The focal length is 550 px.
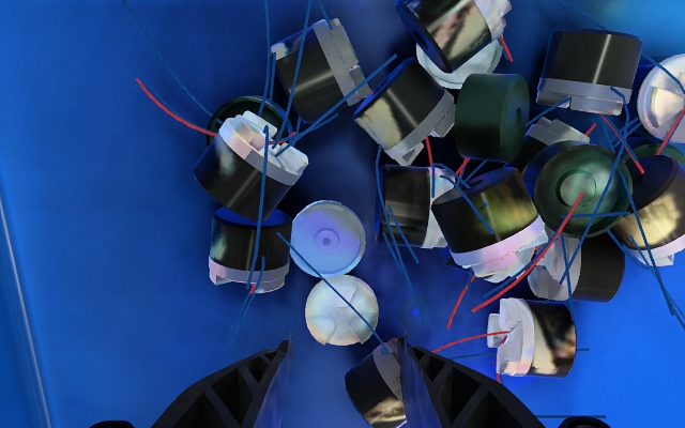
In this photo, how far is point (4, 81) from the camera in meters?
0.137

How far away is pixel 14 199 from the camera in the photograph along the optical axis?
0.144 meters

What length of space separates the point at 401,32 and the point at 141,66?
6.4cm

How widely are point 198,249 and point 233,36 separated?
5.6 centimetres

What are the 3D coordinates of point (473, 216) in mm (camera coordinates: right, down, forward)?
(26, 1, 108)

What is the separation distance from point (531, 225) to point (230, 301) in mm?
84

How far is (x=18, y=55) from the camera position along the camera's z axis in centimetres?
13.5

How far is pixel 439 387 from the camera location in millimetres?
106

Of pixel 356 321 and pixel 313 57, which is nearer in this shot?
pixel 313 57

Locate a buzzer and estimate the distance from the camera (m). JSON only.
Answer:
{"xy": [240, 147], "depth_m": 0.111}

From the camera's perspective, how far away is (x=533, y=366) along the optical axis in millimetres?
136

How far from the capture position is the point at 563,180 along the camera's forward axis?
11.5 cm

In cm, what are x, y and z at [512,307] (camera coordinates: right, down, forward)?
(4.3, 2.4, 13.9)

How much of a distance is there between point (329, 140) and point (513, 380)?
8.7cm

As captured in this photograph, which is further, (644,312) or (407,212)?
(644,312)

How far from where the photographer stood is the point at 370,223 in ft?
0.479

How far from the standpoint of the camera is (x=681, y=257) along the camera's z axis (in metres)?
0.148
